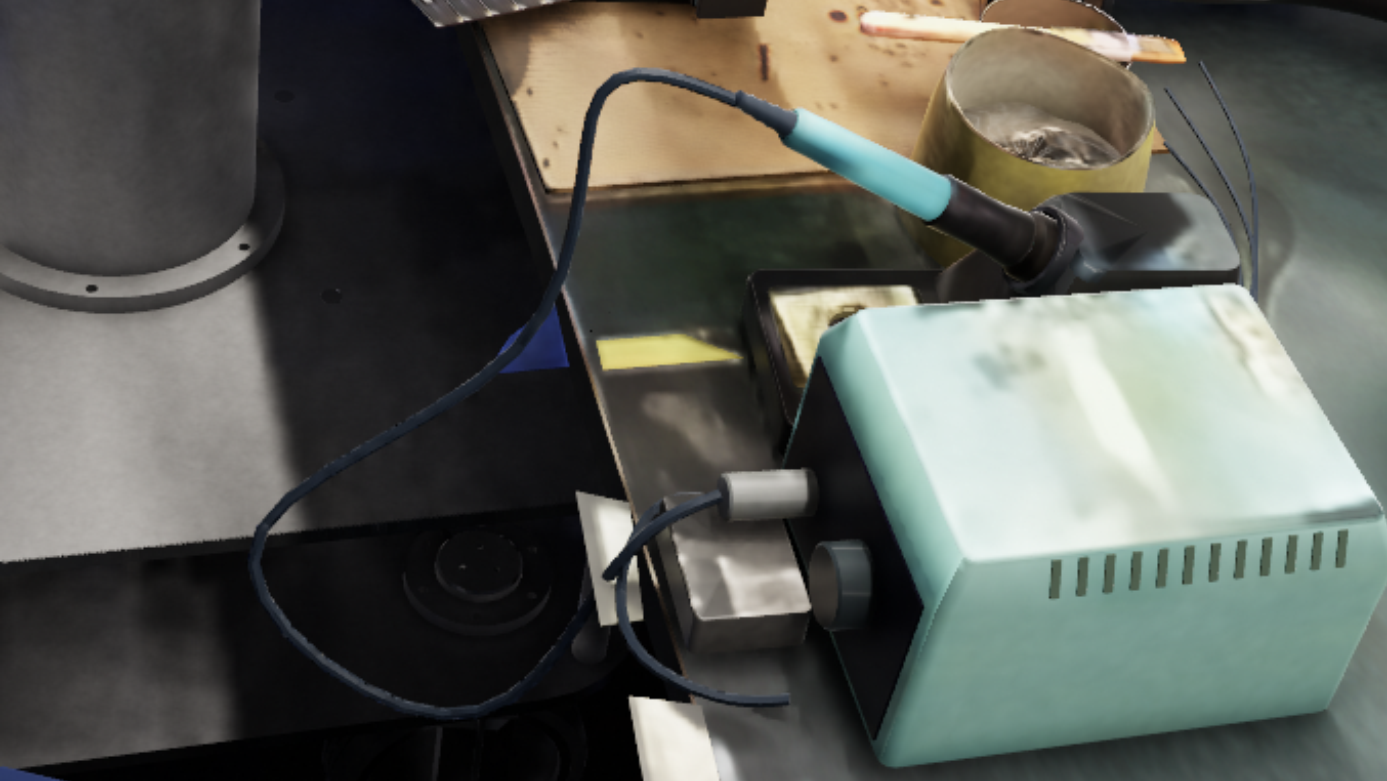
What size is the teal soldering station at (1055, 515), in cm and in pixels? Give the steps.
Real span ≈ 18.5 cm
Edges: (799, 549), (1361, 475)
Apparent span = √((1361 − 799)² + (549 − 475)²) = 567 px
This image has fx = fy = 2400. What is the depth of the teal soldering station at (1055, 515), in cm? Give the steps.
Distance = focal length × real span / apparent span = 2400 × 18.5 / 567 = 78.3 cm
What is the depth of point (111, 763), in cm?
128.7
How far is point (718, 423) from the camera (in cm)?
86.6
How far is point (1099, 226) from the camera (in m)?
0.87
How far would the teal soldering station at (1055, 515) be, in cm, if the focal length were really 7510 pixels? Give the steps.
Distance = focal length × real span / apparent span = 7510 × 18.5 / 567 = 245.0 cm
